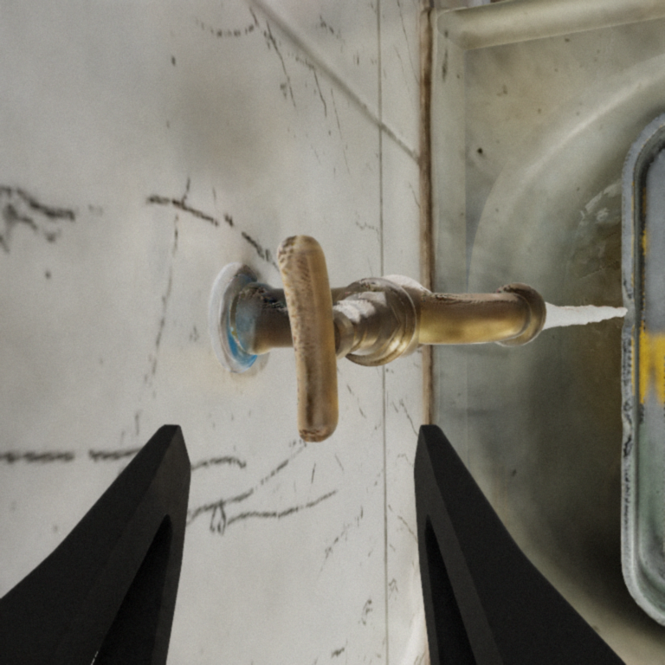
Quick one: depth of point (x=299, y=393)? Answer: Measured from the camera, point (x=299, y=393) is 13.5 centimetres away.
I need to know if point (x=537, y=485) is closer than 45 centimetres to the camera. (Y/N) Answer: N
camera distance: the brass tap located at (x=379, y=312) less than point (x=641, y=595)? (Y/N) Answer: Y
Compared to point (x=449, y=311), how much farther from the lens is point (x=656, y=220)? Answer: The distance from the camera to point (x=656, y=220) minus the distance to point (x=449, y=311) comes out to 32.5 centimetres.
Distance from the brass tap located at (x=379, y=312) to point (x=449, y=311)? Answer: Measured in 3D, the distance from point (x=449, y=311) to the brass tap located at (x=379, y=312) is 2.8 centimetres.
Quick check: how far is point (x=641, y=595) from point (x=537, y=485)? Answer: The distance of point (x=641, y=595) from point (x=537, y=485) is about 12.0 centimetres.
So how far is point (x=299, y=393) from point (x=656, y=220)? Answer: Point (x=299, y=393) and point (x=656, y=220) are 48.1 centimetres apart.
